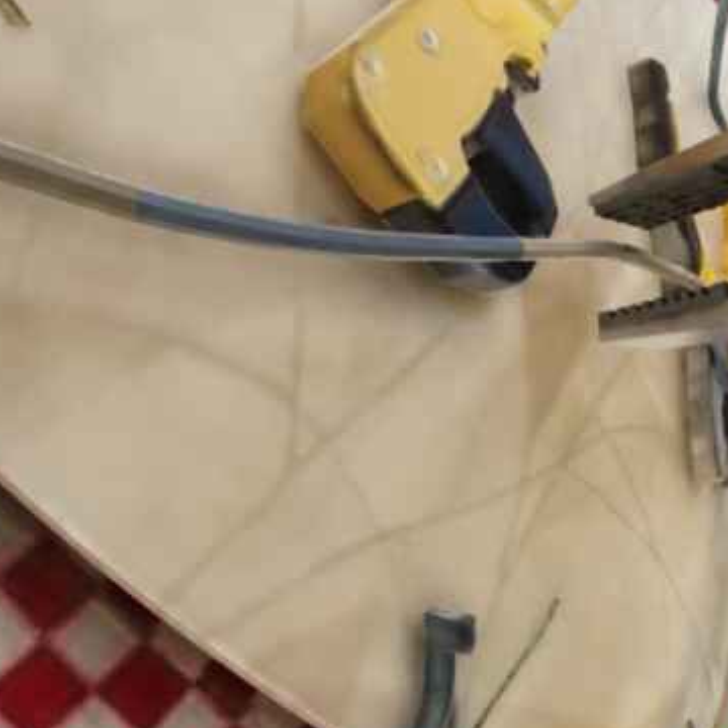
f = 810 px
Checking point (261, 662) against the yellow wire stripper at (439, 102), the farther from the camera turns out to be the yellow wire stripper at (439, 102).
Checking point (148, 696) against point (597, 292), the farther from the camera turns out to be point (597, 292).
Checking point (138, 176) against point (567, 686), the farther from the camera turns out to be point (567, 686).
